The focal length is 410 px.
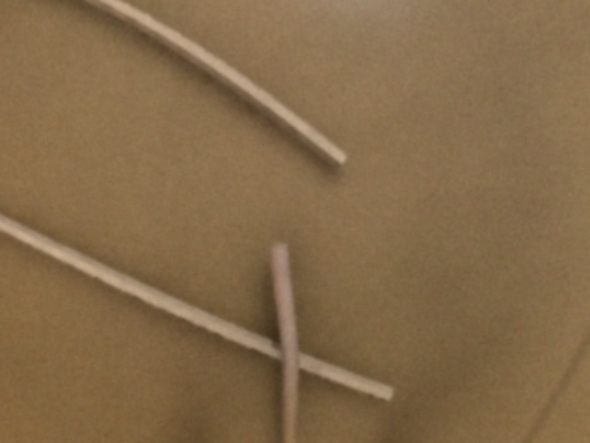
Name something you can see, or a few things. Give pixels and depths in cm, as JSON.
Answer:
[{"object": "straw strand", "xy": [166, 32], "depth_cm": 6.8}, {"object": "straw length", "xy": [107, 272], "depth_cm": 7.4}, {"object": "straw offcut", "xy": [283, 302], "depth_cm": 7.2}]

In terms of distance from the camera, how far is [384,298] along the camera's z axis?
8.1 centimetres

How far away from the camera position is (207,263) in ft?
0.26

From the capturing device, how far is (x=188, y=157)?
75 mm

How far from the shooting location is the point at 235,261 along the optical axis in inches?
3.09

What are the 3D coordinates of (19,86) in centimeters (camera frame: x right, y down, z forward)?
(-5.8, -2.8, 7.0)

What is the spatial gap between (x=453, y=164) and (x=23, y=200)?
0.292ft

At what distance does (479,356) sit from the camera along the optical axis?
8.5cm

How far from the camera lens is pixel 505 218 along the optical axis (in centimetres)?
8.1

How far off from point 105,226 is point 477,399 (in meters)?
0.09

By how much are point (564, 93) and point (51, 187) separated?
0.372 feet

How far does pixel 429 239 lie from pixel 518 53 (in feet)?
0.15

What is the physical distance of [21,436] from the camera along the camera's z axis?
0.270 feet

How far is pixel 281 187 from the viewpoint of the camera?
77 mm

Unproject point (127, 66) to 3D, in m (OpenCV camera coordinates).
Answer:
(-0.032, -0.030, 0.072)
